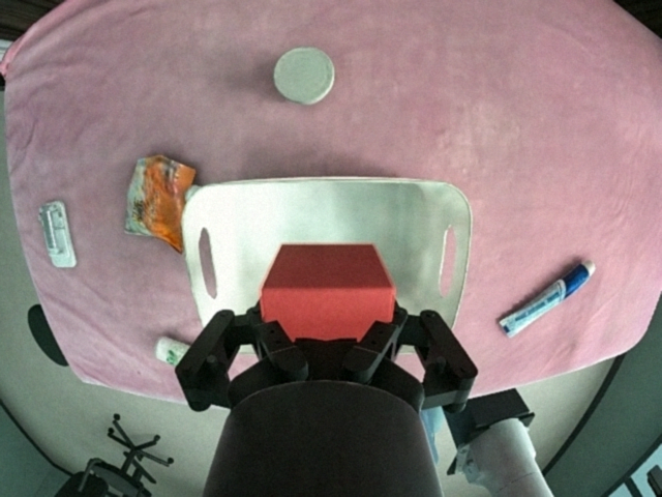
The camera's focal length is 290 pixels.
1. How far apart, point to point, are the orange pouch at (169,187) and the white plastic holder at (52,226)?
25.7 cm.
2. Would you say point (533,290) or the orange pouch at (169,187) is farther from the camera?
Point (533,290).
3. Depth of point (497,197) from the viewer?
31.6 cm.
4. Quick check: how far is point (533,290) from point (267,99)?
44.1 cm.
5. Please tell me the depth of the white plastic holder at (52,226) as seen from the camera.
30.6 cm.
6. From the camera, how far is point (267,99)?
28.2 cm.
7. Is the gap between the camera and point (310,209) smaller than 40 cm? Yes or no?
Yes.
